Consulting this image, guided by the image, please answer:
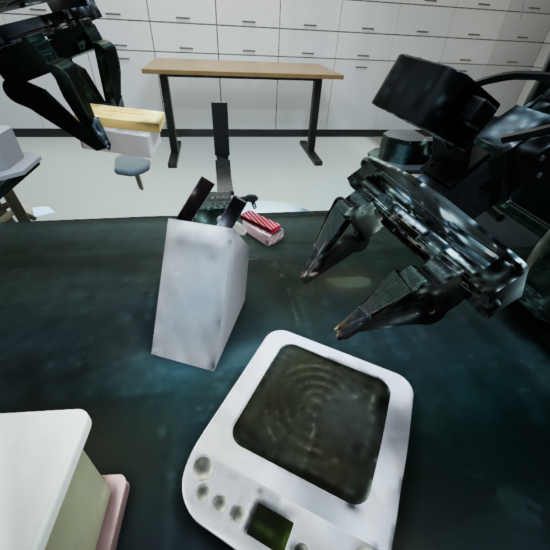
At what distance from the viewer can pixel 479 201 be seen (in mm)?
222

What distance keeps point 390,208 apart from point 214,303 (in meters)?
0.199

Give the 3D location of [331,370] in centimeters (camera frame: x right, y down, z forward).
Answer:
(5.6, 9.4, 31.9)

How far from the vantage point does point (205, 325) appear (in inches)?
13.63

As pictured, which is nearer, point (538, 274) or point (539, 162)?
point (539, 162)

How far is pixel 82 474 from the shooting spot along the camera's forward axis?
207 mm

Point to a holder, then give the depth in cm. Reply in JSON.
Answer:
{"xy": [203, 253], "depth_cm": 34.0}

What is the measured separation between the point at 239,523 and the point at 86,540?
9.8 cm

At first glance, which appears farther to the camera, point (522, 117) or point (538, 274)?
point (538, 274)

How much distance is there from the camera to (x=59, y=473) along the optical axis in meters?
0.171

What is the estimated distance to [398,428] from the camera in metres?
0.276

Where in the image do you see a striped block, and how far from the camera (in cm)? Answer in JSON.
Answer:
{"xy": [268, 227], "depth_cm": 53.3}

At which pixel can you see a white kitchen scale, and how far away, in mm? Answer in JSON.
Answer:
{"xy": [305, 475], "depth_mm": 246}

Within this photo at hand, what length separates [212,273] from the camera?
34.0 cm

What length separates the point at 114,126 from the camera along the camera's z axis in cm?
29.4

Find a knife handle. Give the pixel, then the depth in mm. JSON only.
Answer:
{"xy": [199, 189], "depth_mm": 344}

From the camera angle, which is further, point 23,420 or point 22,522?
point 23,420

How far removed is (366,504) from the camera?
0.233 m

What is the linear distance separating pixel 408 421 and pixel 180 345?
23.6 centimetres

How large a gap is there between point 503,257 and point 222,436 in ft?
0.783

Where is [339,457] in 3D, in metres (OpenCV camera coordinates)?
(0.051, 0.143, 0.257)
